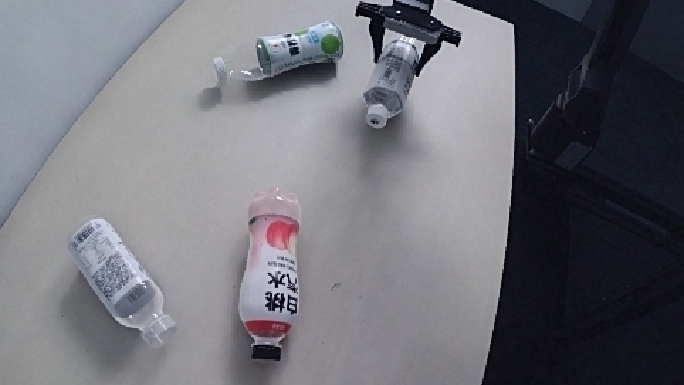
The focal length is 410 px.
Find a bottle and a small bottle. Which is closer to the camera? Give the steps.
Bottle: pixel (399, 81), depth ≈ 56.7 cm
Small bottle: pixel (90, 255), depth ≈ 43.2 cm
Compare the depths: 43.2 < 56.7
Answer: small bottle
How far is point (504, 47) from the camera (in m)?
0.772
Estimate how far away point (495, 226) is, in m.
0.554
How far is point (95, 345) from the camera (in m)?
0.439
